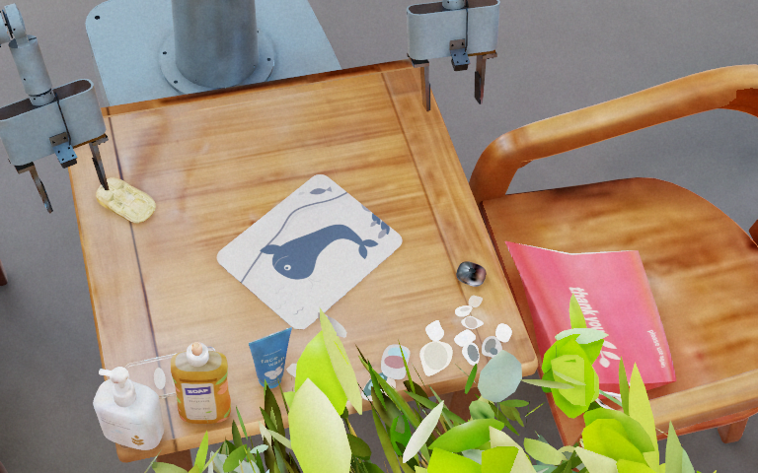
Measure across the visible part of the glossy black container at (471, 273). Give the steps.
Real size ≈ 5.1 cm
Edge pixels: (457, 269), (485, 278)
Size in pixels = sqrt((485 - 457)^2 + (278 - 269)^2) = 29 px
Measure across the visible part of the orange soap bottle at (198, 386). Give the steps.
Real size ≈ 7.7 cm
Edge pixels: (175, 389), (227, 384)
Size in pixels = sqrt((227 - 175)^2 + (389 - 384)^2) = 52 px
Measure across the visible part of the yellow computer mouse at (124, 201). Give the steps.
Real size ≈ 5.6 cm
Edge pixels: (118, 214), (133, 187)
Size in pixels = sqrt((133 - 118)^2 + (214 - 187)^2) = 31 px
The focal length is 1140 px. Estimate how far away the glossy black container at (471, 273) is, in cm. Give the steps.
Depth = focal length * real size / size in pixels = 1140 * 5.1 / 29 = 200.5 cm
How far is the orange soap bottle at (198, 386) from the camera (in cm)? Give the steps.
Depth = focal length * real size / size in pixels = 1140 * 7.7 / 52 = 168.8 cm
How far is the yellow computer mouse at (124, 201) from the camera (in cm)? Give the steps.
Depth = focal length * real size / size in pixels = 1140 * 5.6 / 31 = 205.9 cm
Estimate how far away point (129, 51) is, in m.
2.490
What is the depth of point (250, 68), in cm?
244.6
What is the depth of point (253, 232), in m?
1.987
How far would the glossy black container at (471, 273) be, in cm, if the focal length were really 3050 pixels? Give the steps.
Depth = focal length * real size / size in pixels = 3050 * 5.1 / 29 = 536.4 cm
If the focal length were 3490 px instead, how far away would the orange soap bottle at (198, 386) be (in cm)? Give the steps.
Depth = focal length * real size / size in pixels = 3490 * 7.7 / 52 = 516.8 cm
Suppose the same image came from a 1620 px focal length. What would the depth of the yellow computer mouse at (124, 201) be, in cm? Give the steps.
Depth = focal length * real size / size in pixels = 1620 * 5.6 / 31 = 292.6 cm
